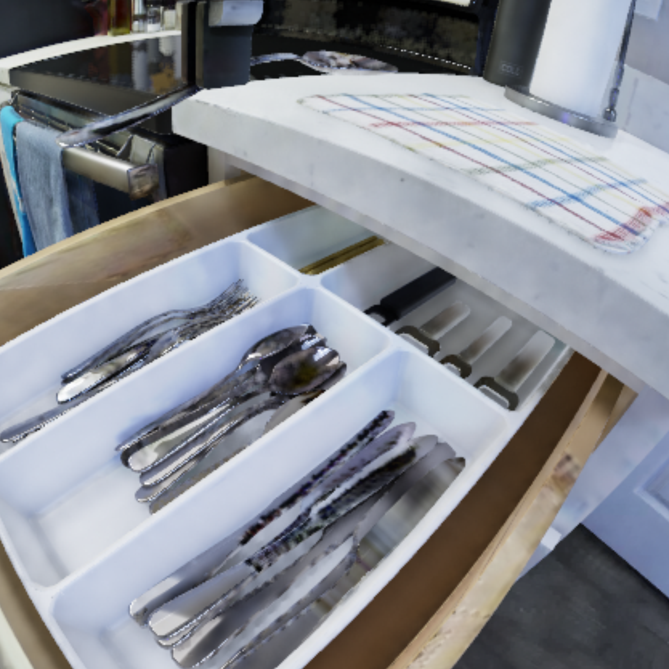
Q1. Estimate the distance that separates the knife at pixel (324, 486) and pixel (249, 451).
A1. 65 mm

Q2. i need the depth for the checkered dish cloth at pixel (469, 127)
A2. 346 mm

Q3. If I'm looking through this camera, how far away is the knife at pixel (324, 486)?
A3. 277 mm

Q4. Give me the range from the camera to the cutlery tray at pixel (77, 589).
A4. 170 mm

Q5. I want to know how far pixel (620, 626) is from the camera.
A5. 834 mm

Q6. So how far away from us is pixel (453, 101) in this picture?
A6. 429 mm

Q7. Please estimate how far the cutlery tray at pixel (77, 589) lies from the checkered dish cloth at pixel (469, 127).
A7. 409 mm

